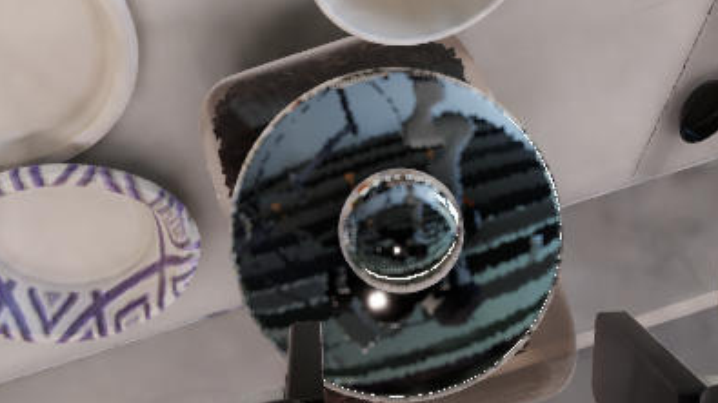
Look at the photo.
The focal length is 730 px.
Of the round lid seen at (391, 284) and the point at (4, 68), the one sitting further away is the point at (4, 68).
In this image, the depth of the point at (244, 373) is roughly 49.0 centimeters.
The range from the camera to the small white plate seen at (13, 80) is 35.6 centimeters.
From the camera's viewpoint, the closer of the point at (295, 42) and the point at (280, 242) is the point at (280, 242).
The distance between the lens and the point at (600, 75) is 46.7 centimeters.
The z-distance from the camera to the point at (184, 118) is 40.2 centimeters.
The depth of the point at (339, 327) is 26.9 centimeters.
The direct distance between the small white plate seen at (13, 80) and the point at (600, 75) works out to 34.5 centimeters.
